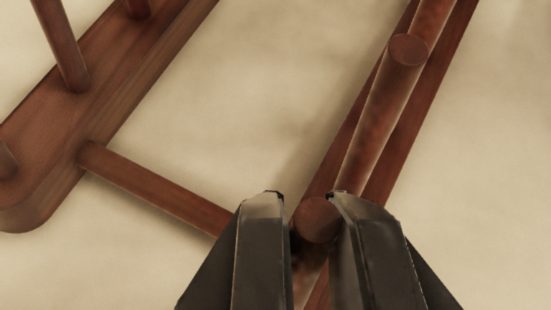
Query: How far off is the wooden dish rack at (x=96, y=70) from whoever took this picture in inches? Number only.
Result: 7.5
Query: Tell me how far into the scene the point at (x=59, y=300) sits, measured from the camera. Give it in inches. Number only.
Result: 6.8
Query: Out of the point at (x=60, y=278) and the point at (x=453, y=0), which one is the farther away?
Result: point at (x=60, y=278)
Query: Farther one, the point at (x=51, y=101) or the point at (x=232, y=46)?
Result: point at (x=232, y=46)
